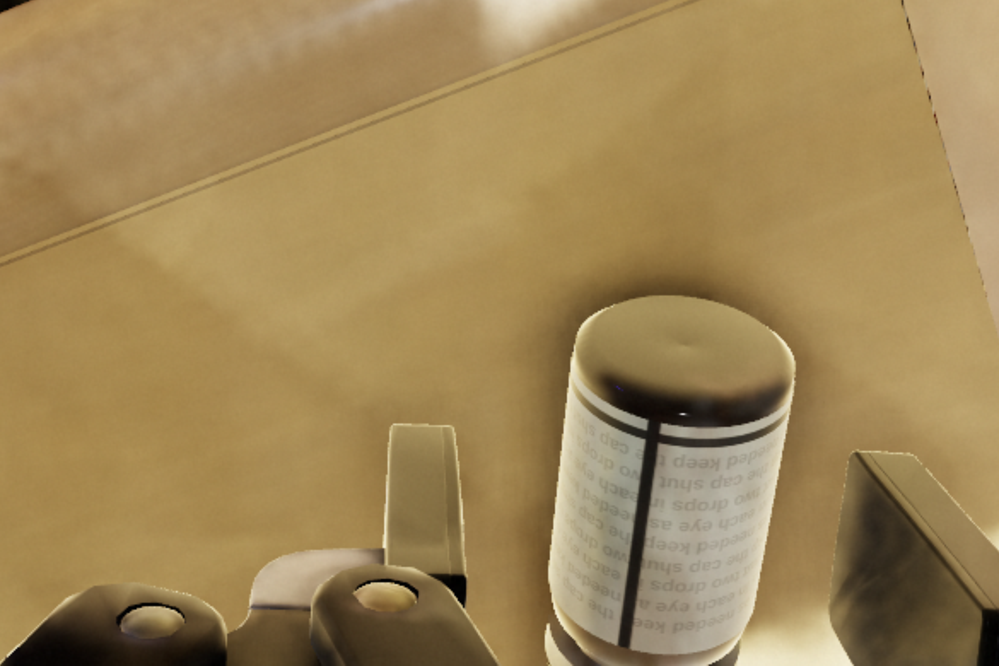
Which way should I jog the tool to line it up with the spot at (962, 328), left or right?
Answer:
right
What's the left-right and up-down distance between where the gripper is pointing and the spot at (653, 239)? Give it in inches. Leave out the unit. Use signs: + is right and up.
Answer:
(0, 1)
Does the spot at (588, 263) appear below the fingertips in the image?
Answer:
no
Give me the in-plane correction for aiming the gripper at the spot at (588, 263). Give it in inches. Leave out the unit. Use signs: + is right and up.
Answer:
(0, 1)
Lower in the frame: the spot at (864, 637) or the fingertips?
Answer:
the spot at (864, 637)
